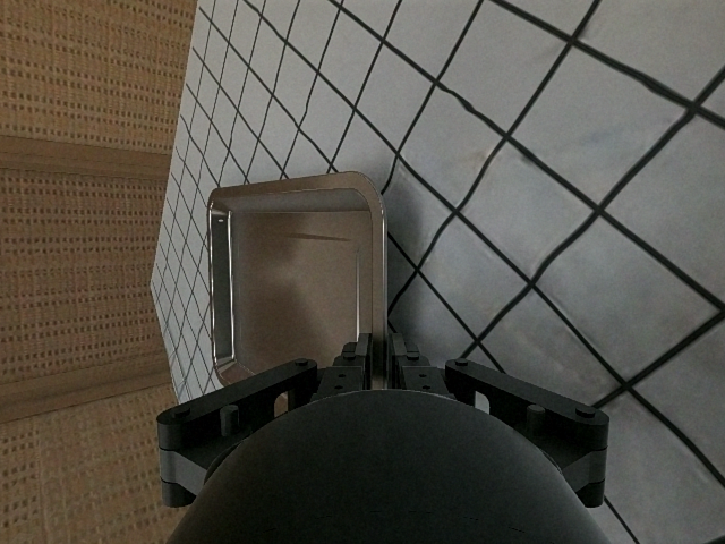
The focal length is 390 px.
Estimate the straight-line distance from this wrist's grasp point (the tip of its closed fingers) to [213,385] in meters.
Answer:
0.310

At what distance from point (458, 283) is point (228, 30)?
0.315 metres

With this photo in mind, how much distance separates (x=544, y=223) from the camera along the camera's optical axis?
0.481ft

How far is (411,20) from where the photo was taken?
0.190 meters

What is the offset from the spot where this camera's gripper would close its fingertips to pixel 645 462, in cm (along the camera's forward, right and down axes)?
(-6.5, 8.6, 2.2)

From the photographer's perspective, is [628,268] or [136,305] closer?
[628,268]

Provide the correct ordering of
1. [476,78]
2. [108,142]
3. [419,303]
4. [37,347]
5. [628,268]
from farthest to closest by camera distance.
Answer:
1. [108,142]
2. [37,347]
3. [419,303]
4. [476,78]
5. [628,268]

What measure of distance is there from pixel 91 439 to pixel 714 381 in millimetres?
963

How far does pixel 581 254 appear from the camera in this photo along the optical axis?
0.137m

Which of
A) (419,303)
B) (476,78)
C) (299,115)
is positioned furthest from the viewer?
(299,115)

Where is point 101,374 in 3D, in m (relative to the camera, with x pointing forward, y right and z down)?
(0.876, -0.568, 0.224)

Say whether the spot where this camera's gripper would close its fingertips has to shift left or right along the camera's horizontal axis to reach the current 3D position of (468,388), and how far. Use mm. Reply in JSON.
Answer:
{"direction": "right", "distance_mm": 30}

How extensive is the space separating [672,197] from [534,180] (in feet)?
0.147

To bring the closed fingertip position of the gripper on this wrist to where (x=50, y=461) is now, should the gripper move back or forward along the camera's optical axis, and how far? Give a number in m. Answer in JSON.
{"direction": "forward", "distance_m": 0.533}

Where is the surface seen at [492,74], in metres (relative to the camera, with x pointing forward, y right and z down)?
(0.160, 0.054, -0.082)

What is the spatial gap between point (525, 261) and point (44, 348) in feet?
3.248

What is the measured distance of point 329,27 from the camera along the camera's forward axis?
0.782 ft

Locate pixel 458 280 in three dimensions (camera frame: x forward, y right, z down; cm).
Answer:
(18.0, 4.5, 0.4)

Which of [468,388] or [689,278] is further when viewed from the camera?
[468,388]

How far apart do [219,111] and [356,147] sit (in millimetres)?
208

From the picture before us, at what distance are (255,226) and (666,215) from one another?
274mm

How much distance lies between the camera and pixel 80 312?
86.4 cm

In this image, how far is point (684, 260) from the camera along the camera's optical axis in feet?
0.377

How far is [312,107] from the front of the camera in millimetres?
259

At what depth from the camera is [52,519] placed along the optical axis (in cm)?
65.8

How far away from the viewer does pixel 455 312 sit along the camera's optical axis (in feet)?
0.601

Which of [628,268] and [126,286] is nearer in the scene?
[628,268]
